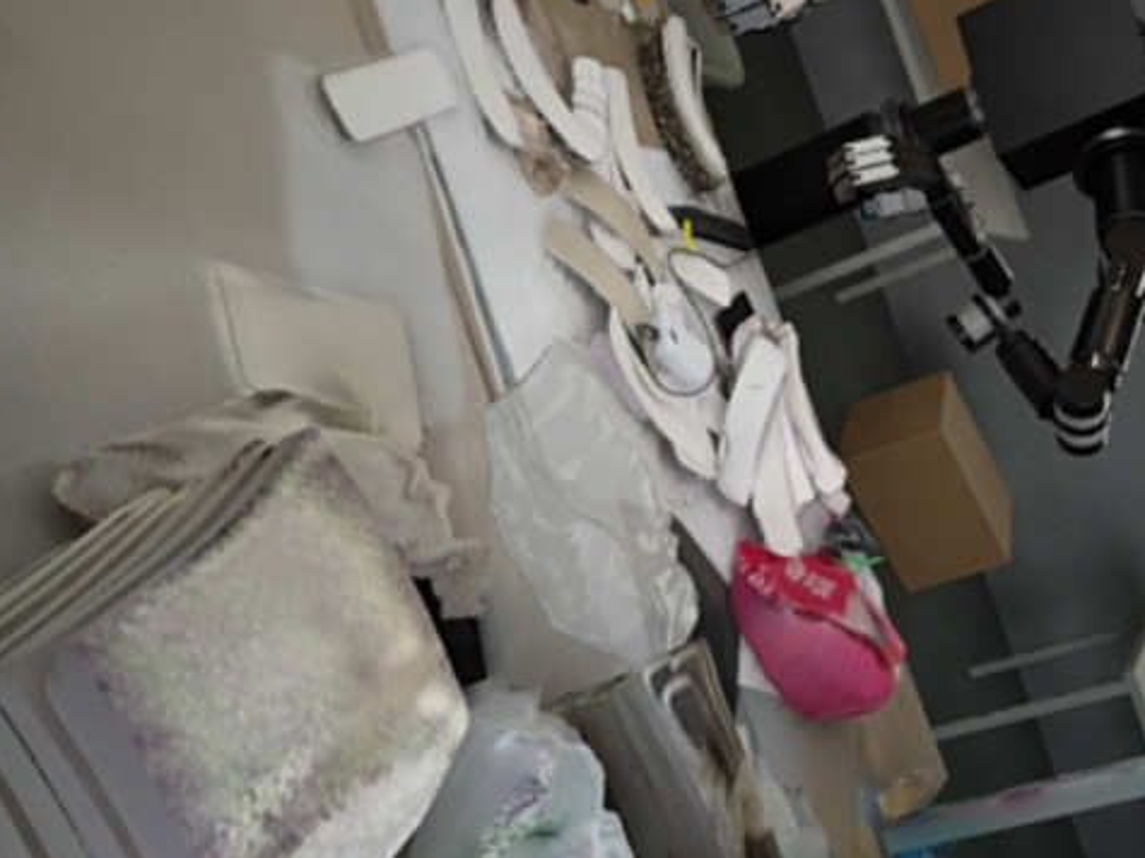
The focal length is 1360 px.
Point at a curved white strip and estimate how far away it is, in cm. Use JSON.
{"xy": [517, 44], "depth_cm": 173.5}
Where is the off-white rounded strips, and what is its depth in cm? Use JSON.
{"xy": [796, 406], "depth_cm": 201.6}
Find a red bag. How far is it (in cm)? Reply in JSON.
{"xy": [818, 647], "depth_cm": 177.2}
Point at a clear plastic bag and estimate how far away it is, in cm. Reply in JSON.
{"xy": [642, 598], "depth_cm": 139.2}
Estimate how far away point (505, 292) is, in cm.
153.1
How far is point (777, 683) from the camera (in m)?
1.80
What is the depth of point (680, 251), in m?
1.99
